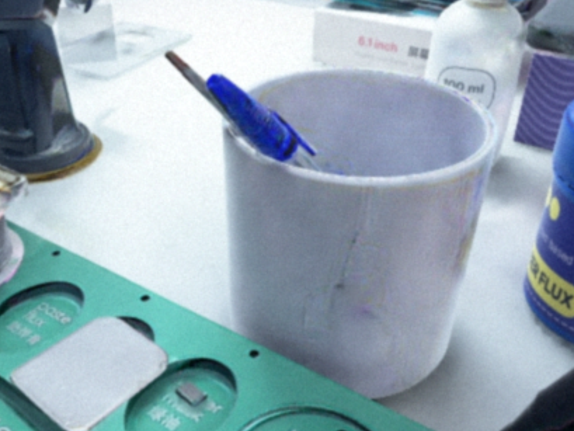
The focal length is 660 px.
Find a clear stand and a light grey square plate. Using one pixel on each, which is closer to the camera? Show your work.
Clear stand: pixel (89, 51), depth ≈ 48.5 cm
Light grey square plate: pixel (65, 372), depth ≈ 20.1 cm
Depths: 20.1 < 48.5
Answer: light grey square plate
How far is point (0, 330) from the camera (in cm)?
22.6
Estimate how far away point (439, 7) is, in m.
0.437
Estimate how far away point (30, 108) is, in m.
0.336
